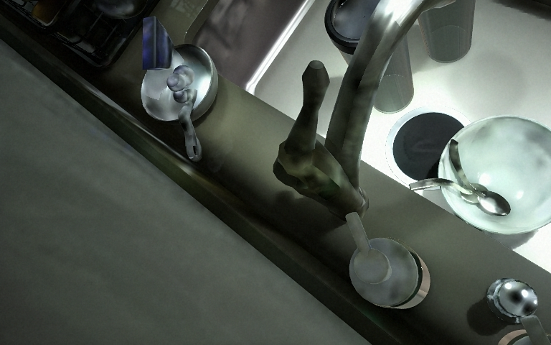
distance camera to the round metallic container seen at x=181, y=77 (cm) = 59
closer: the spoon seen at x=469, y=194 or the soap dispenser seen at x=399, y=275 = soap dispenser
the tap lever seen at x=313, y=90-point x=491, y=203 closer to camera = tap lever seen at x=313, y=90
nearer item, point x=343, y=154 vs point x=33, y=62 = point x=343, y=154
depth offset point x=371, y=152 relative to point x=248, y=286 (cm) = 46
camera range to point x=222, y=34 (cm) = 78
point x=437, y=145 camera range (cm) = 72
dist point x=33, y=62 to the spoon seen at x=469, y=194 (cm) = 67
